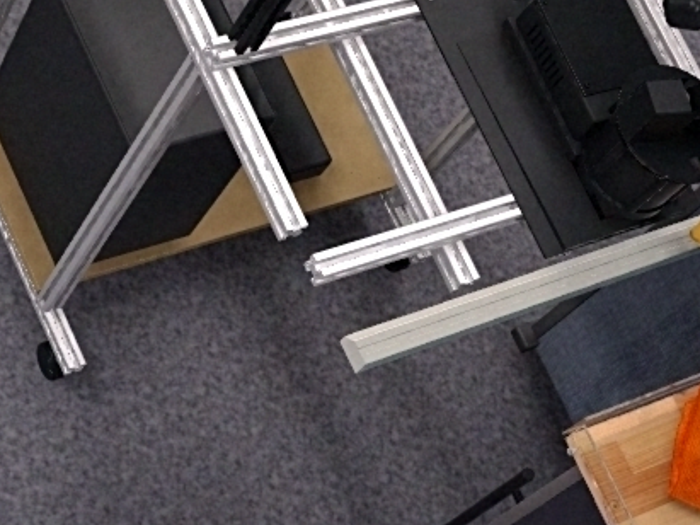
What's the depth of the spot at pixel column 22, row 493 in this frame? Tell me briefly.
The spot at pixel column 22, row 493 sits about 1.98 m away.

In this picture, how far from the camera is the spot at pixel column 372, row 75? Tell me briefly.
1.63 m from the camera.

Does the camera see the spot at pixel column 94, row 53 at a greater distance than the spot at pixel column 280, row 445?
no

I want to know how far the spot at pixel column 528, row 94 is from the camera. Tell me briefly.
The camera is 1.66 m from the spot at pixel column 528, row 94.

